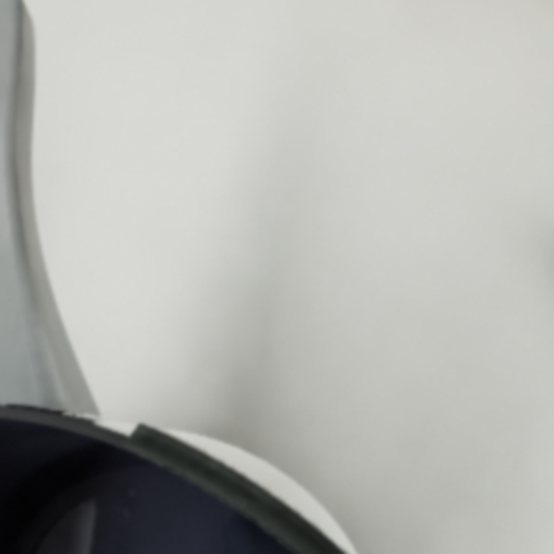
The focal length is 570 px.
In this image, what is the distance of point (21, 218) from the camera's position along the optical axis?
7.3 centimetres

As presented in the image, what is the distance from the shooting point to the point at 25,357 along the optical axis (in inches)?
2.49

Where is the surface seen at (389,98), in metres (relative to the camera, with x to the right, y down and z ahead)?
(0.036, -0.061, 0.183)

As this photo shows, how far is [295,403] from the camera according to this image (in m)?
0.17

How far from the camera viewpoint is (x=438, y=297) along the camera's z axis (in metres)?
0.17

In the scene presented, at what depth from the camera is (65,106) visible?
19.2 centimetres

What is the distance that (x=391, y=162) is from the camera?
0.18 metres

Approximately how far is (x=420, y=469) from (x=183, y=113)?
13.9 cm

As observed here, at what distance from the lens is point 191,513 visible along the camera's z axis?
0.13 meters

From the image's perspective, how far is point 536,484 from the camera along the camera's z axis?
157 mm

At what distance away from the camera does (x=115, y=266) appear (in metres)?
0.18

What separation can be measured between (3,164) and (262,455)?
12.1 centimetres

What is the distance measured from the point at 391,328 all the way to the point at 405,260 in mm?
22

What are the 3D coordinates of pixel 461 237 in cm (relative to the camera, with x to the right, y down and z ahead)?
(5.8, -1.4, 17.3)

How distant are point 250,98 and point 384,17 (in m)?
0.06

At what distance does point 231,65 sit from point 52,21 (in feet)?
0.26

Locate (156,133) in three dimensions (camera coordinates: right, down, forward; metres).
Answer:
(-0.041, -0.049, 0.187)

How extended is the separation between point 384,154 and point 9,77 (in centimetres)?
12.6
